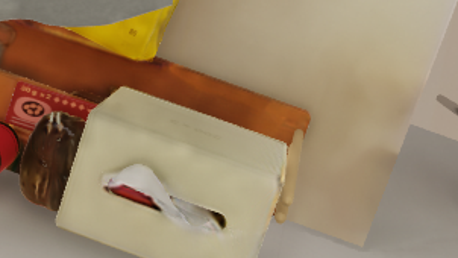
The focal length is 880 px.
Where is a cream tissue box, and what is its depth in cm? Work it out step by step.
Pixel: (125, 193)
Endpoints: (77, 151), (269, 220)
Apparent span = sqrt((269 - 77)^2 + (220 - 151)^2) = 204 px
Real span ≈ 19.2 cm
Depth = focal length * real span / apparent span = 880 * 19.2 / 204 = 82.8 cm
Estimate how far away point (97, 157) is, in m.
0.833
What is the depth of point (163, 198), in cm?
82.1
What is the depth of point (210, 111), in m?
1.059
